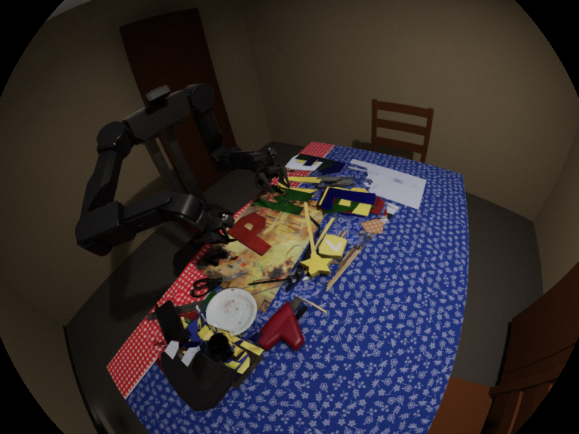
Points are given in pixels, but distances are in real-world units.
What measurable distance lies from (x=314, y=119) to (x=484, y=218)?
2.144 meters

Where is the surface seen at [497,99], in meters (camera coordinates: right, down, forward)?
(1.716, -0.965, 0.982)

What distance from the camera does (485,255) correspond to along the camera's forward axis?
120.1 cm

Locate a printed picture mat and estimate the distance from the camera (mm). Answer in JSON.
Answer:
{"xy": [286, 242], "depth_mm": 707}

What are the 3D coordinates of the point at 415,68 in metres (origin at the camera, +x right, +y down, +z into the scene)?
(1.087, -1.282, 1.321)

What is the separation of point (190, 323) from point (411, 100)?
2220 mm

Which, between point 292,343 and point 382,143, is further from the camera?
point 382,143

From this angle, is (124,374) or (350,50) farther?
(350,50)

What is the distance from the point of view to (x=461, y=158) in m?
1.562

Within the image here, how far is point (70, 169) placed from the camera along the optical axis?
1.113 meters

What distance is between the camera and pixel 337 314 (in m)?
0.510

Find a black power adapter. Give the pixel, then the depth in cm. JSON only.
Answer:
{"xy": [168, 310], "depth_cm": 55.6}

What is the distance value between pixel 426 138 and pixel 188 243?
1.837 meters

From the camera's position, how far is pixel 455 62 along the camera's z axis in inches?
41.32

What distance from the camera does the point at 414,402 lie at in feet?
0.987

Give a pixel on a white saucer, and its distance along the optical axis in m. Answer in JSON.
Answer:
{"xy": [243, 308], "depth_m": 0.555}

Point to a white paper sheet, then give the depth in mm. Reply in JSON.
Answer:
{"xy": [387, 187], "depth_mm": 825}

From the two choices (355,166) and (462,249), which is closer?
(462,249)

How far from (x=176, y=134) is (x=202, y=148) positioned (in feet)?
1.209

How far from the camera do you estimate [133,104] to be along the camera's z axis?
1.395 m

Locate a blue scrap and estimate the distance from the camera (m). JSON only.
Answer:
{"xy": [194, 329], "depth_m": 0.515}

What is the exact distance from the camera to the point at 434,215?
679 millimetres
